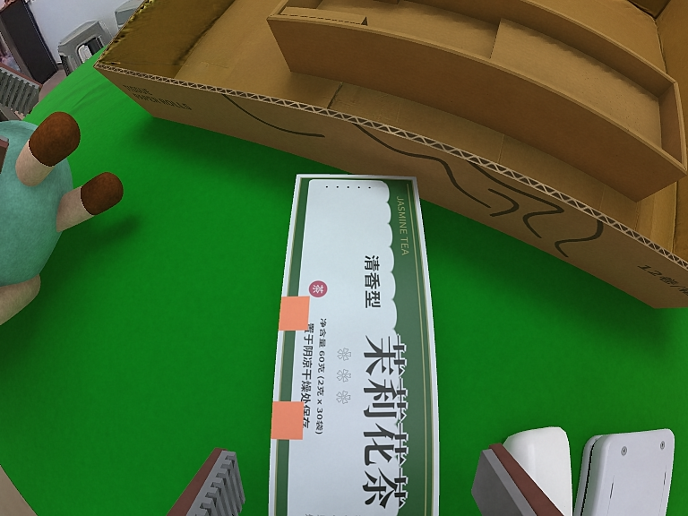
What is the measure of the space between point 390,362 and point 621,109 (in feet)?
0.669

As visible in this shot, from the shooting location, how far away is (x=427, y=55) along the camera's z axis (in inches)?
5.79

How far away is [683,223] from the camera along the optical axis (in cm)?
14.0

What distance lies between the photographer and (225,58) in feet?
0.752

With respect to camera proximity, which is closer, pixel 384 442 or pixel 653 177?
pixel 384 442

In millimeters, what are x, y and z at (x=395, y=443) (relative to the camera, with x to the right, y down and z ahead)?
(18, 63, 98)

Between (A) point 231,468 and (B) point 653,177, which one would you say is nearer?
(A) point 231,468

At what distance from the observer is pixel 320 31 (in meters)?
0.159

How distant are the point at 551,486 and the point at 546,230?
0.119 meters

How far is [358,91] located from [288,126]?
0.074 metres

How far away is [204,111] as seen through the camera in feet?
0.604

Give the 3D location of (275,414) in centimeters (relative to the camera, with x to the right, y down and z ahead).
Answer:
(-2.4, 5.4, 10.3)

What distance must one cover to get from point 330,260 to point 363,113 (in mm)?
120

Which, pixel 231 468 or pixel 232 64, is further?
pixel 232 64

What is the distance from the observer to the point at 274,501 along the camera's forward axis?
0.088m

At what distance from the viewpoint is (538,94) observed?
0.133 metres

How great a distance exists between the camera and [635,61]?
12.3 centimetres
